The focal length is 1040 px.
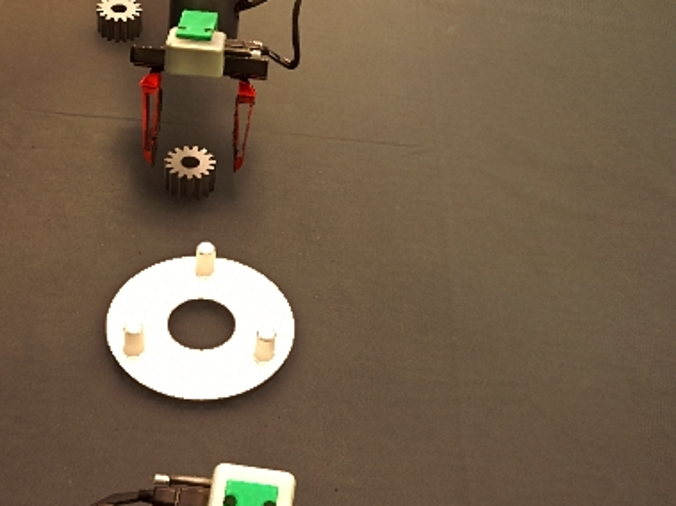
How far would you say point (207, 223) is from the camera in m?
0.856

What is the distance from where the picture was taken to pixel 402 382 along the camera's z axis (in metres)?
0.766

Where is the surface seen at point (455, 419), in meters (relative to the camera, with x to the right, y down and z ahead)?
(0.085, 0.120, 0.748)

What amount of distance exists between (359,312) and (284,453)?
0.472 ft

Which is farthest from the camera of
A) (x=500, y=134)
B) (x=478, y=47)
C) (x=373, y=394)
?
(x=478, y=47)

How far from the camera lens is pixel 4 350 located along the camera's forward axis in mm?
742

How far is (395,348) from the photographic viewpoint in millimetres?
787

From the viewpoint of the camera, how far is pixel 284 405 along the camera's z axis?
29.07 inches

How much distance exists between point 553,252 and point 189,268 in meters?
0.307

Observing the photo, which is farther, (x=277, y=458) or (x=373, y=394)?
(x=373, y=394)

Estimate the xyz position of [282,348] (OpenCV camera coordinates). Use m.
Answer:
(-0.041, 0.070, 0.764)

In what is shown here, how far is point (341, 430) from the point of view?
72.9cm

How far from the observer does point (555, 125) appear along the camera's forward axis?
1.006m

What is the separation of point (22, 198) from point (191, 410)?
251 millimetres

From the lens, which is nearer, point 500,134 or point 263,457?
point 263,457

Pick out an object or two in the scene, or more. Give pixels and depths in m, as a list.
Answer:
- metal gear (116, 24): 0.996 m
- silver round plate (141, 314): 0.770 m

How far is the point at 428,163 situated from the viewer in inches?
37.17

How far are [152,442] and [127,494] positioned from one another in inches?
7.46
